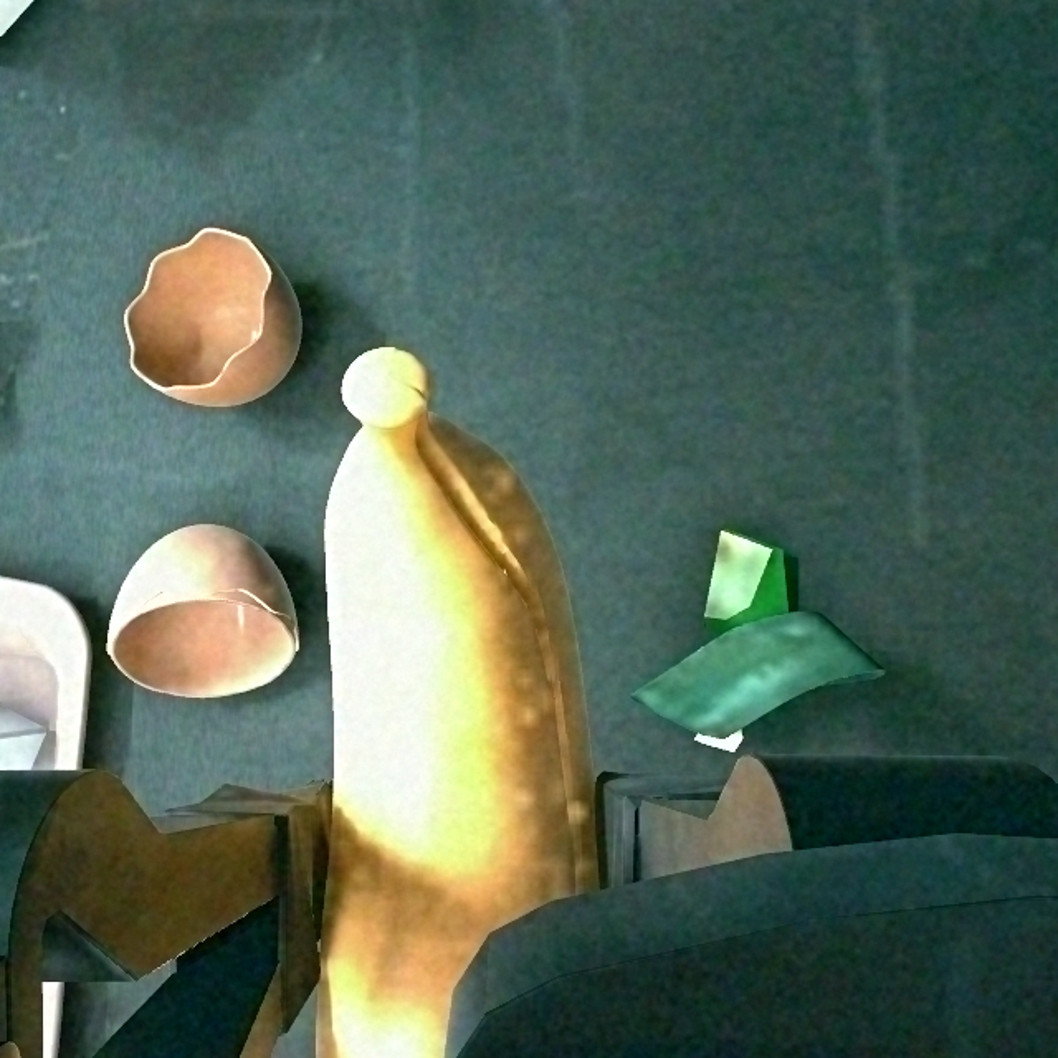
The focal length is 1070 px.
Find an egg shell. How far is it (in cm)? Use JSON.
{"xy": [215, 309], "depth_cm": 28.2}
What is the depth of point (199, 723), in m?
0.279
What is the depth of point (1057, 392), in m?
0.243
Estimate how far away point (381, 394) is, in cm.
10.6
